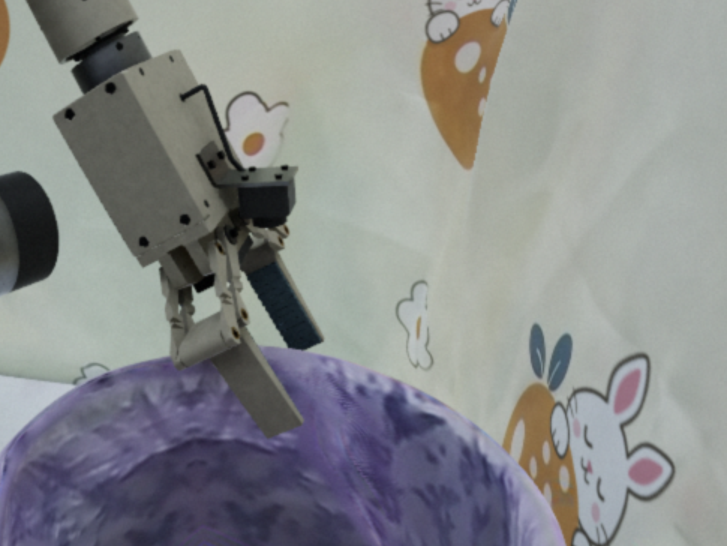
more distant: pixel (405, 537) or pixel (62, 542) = pixel (405, 537)
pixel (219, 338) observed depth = 33 cm
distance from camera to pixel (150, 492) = 41 cm
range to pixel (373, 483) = 41 cm
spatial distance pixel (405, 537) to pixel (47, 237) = 29 cm
